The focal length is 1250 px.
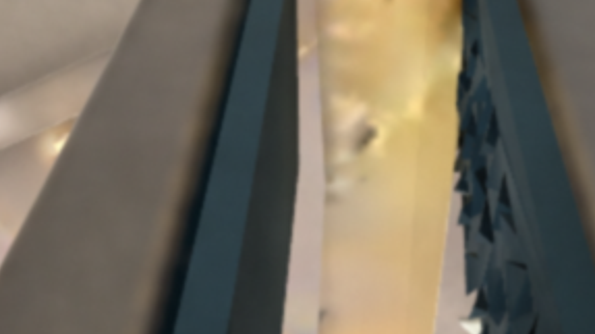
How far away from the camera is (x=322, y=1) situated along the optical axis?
0.289ft

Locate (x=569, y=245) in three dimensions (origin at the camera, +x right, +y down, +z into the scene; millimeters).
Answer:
(12, 3, 54)

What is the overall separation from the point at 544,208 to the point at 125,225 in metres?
0.019

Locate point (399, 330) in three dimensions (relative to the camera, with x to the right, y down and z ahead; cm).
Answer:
(0.8, 1.3, 9.7)

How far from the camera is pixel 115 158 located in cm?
6.0

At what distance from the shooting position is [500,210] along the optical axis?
63mm

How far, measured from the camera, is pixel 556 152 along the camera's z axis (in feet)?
0.202

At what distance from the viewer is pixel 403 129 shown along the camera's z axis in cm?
9.1

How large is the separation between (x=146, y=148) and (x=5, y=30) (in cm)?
10.5

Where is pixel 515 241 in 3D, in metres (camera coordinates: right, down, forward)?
(0.010, 0.004, 0.059)

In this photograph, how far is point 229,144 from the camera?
0.200ft

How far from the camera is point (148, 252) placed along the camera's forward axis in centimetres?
5.3

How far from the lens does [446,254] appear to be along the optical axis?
0.172m

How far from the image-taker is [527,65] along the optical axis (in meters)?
0.071
